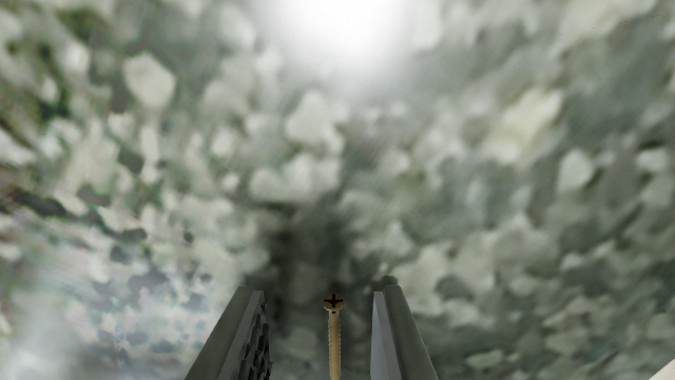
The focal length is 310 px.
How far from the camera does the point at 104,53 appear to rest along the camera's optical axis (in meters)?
0.062

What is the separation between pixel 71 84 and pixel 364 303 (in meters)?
0.082

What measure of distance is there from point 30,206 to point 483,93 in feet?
0.345

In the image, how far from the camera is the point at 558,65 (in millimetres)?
63

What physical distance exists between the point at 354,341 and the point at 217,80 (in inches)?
2.89

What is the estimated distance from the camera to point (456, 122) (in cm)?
6.6

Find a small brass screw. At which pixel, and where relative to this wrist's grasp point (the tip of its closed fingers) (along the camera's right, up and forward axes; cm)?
(329,301), offset (0.2, 0.7, 0.0)

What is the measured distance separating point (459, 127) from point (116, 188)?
0.256 ft

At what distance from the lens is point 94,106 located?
6.6cm

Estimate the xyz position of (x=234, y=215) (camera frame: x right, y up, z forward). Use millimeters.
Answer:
(-24, -6, 74)

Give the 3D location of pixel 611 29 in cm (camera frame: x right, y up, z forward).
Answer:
(5.3, 3.1, 6.1)

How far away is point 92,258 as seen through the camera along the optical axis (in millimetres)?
77

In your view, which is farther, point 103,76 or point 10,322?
point 10,322

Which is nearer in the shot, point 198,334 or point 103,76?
point 103,76

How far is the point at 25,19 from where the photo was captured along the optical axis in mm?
60

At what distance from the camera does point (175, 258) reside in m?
0.077

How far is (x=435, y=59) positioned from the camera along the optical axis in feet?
0.205
